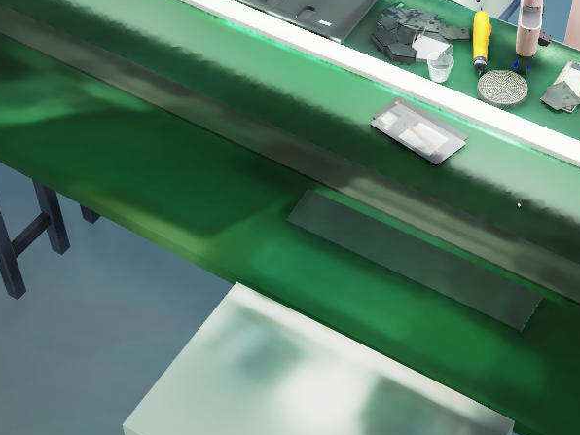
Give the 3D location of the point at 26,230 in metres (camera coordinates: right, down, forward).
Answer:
(-0.734, 0.035, 3.148)

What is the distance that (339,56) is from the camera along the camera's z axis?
272.6 cm

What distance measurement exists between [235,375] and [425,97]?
859 mm

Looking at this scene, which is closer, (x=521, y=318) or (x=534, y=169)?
(x=521, y=318)

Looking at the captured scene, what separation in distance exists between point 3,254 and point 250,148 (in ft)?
2.961

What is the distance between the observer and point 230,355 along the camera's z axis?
2.186 m

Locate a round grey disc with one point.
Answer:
(513, 92)

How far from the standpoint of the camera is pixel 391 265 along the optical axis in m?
2.314

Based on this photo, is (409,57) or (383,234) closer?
(383,234)

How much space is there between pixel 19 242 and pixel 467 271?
137.8 cm

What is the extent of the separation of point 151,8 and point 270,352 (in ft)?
3.621

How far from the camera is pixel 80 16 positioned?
113.03 inches

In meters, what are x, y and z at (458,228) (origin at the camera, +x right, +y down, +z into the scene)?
(0.354, 0.022, 2.372)

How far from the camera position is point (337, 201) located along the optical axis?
2429 mm

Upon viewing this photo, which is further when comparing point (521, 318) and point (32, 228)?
point (32, 228)

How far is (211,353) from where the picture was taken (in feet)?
7.185

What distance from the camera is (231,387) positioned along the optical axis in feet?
7.019

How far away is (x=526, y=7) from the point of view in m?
2.563
